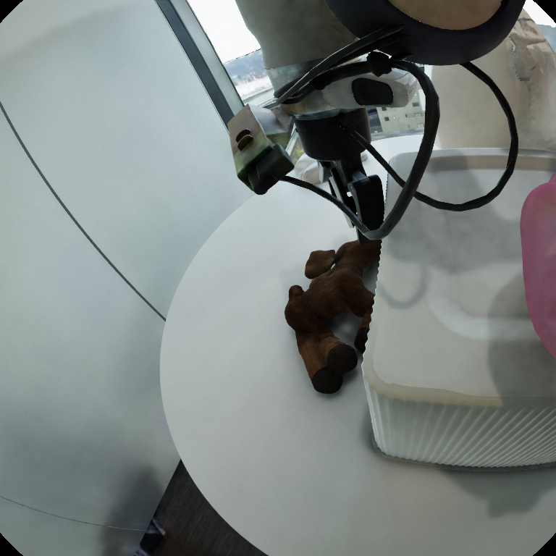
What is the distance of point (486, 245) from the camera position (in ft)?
0.44

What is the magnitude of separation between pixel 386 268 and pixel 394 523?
0.23 meters

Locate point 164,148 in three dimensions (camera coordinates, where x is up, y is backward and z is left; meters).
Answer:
(0.578, -0.988, 0.507)

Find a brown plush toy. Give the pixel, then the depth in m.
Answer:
(321, 360), 0.264 m

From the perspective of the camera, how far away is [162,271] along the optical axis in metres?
1.02

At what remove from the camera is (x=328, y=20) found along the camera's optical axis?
12.0 cm

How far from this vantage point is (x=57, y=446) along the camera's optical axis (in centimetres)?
54.0

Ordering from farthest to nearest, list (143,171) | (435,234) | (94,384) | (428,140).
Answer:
(143,171), (94,384), (435,234), (428,140)

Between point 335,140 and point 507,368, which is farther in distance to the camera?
point 335,140

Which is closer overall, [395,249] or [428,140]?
[428,140]

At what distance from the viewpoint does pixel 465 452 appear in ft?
0.39

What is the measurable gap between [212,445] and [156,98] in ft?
4.28

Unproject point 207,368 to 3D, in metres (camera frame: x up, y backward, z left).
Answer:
(-0.134, -0.359, 0.104)

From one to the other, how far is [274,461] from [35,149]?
1.05 metres

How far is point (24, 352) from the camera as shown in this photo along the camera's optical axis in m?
0.52

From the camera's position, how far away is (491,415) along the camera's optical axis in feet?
0.25

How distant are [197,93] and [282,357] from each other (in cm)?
141.5

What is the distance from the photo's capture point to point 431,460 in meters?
0.16
